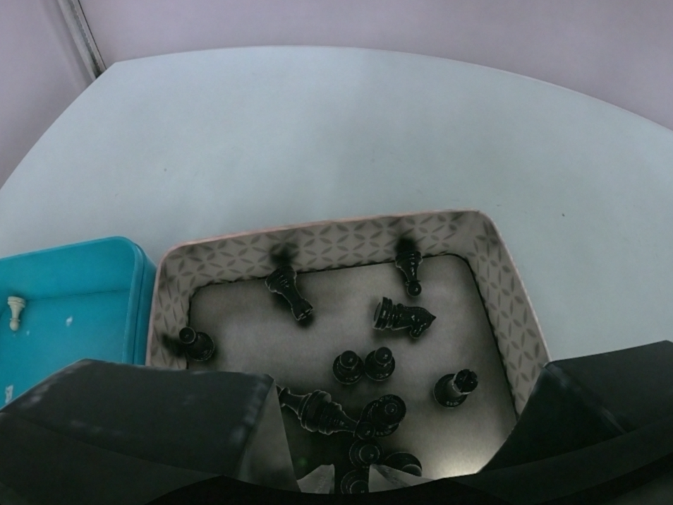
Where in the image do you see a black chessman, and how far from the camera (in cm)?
(391,413), 12.0 cm

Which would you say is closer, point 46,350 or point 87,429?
point 87,429

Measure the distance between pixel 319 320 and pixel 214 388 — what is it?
164mm

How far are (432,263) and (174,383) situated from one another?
194 millimetres

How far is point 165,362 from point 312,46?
40.0cm

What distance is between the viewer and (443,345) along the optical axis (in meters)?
0.176

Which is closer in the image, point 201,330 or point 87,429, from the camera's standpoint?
point 87,429

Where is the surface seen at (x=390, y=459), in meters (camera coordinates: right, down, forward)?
(0.025, 0.095, 0.139)

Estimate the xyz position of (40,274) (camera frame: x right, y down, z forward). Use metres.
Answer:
(-0.190, 0.014, 0.164)

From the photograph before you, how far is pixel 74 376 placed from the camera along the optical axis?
0.072 feet

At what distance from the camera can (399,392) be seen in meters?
0.163

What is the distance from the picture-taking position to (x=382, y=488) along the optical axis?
0.282 ft

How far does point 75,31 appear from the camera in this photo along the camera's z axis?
1.096 ft

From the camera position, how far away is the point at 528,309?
141 millimetres

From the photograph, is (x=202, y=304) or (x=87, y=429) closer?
(x=87, y=429)

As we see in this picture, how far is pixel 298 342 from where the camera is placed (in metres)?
0.178

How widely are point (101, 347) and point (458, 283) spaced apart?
224mm

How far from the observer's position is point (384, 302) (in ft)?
0.562
